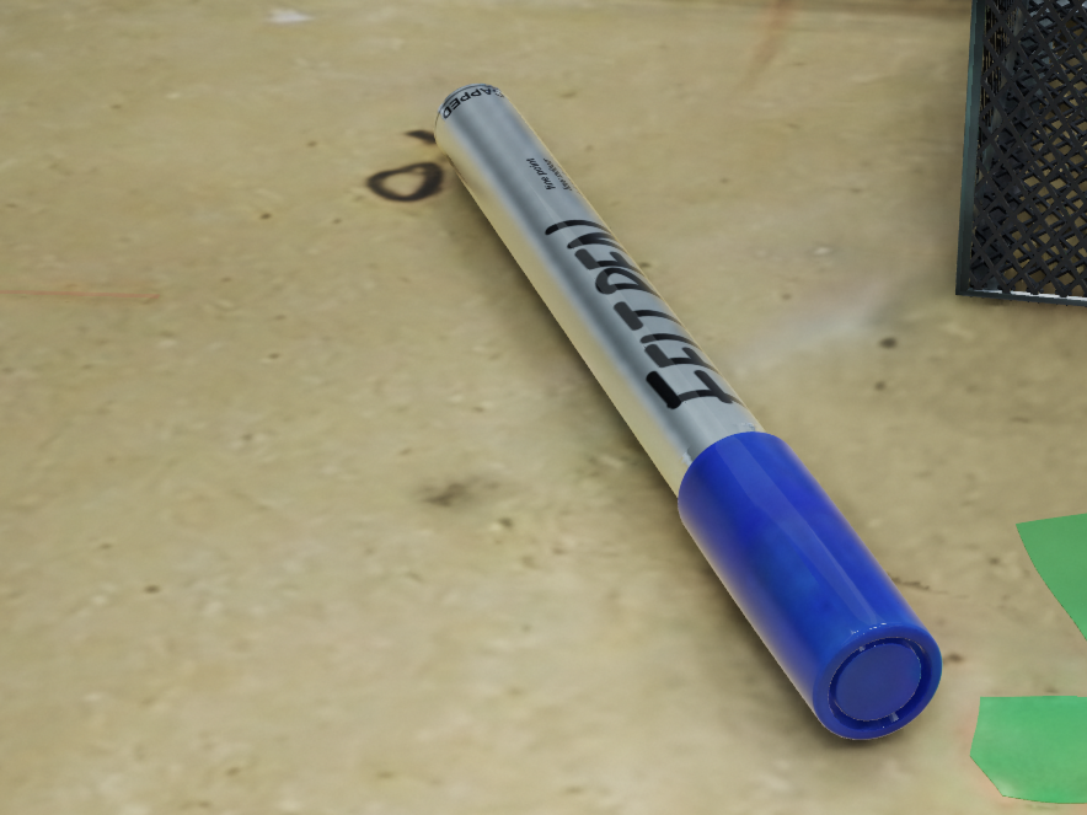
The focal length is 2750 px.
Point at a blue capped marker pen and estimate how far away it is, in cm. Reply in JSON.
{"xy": [608, 322], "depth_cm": 37.2}
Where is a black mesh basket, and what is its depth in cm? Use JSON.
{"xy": [1022, 42], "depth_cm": 46.8}
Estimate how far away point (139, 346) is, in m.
0.399
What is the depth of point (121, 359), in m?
0.396
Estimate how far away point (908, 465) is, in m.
0.365
